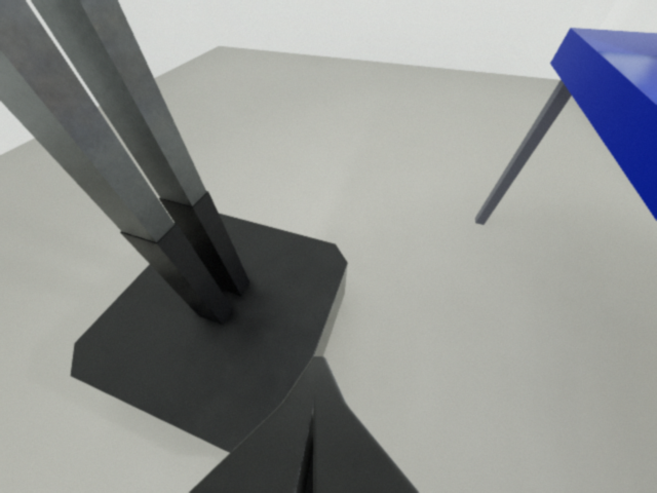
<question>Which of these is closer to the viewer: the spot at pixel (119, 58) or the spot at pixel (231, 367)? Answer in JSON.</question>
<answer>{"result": "spot at pixel (119, 58)"}</answer>
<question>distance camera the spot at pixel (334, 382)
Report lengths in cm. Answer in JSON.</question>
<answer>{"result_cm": 6.9}</answer>
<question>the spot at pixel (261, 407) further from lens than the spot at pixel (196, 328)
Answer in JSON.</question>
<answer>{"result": false}</answer>
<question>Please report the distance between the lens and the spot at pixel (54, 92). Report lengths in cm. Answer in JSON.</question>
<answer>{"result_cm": 26.8}</answer>
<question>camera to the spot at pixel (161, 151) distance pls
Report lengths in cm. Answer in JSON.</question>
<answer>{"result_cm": 40.1}</answer>
